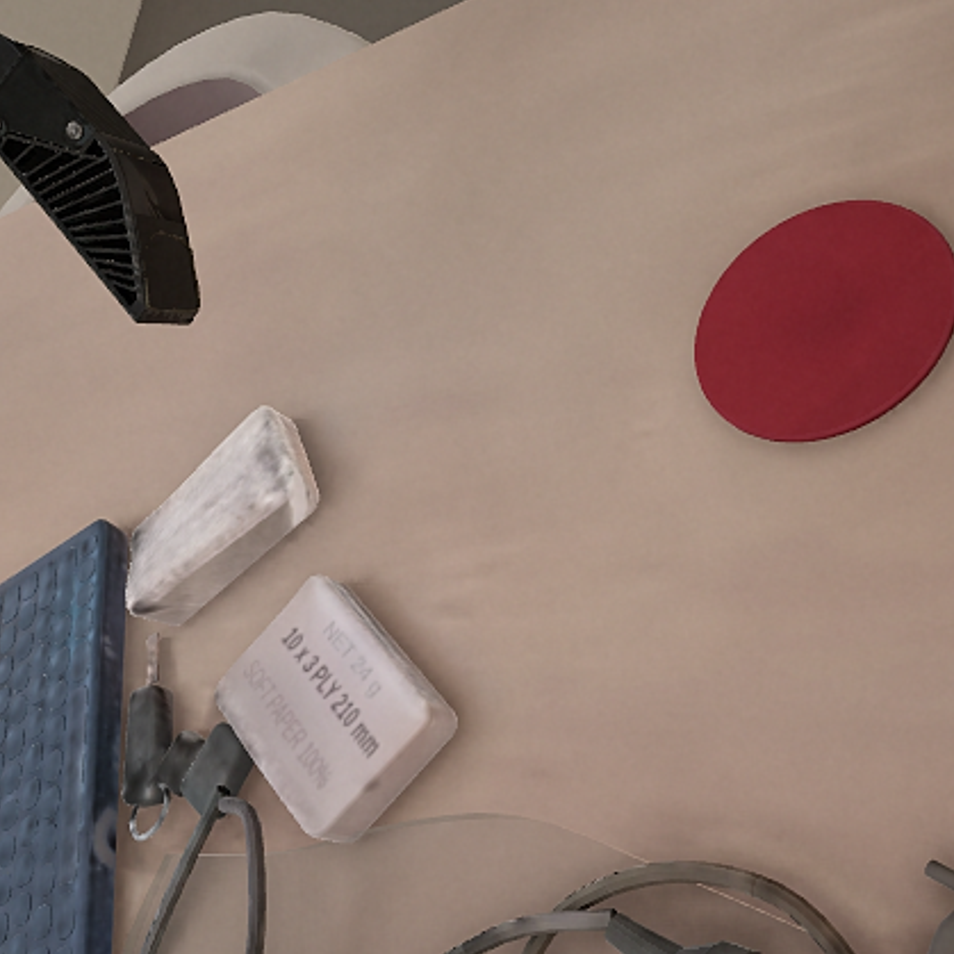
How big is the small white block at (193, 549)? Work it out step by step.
Real size: about 11.5 cm
Endpoints: (130, 612), (301, 444)
Size in pixels = sqrt((301 - 130)^2 + (612 - 444)^2) = 240 px
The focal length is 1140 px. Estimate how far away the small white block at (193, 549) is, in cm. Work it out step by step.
Depth = focal length * real size / size in pixels = 1140 * 11.5 / 240 = 54.6 cm
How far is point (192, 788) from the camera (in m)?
0.496
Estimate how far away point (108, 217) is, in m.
0.285
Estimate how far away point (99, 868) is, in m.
0.519
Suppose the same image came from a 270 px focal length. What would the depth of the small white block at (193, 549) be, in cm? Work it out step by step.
Depth = focal length * real size / size in pixels = 270 * 11.5 / 240 = 12.9 cm
